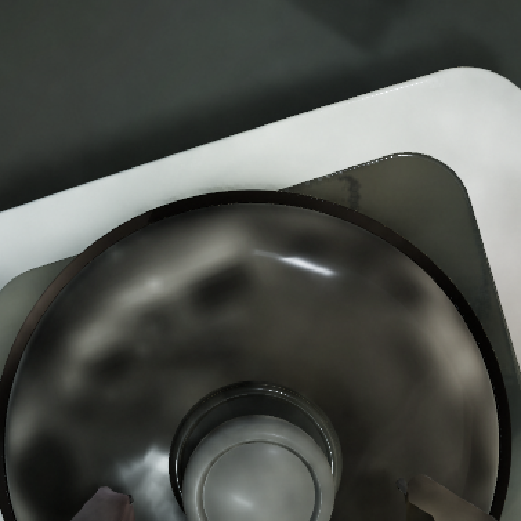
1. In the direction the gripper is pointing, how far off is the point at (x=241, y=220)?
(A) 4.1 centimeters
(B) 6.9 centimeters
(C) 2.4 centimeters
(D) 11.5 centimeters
(A) 4.1 centimeters
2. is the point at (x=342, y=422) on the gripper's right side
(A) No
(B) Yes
(B) Yes
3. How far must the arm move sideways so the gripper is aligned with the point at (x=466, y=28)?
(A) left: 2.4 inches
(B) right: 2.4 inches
(B) right: 2.4 inches
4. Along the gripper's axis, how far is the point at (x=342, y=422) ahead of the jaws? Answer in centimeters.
1.5 centimeters
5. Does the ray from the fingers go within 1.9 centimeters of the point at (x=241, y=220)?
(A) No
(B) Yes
(A) No
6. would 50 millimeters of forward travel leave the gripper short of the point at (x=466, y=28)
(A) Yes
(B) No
(A) Yes
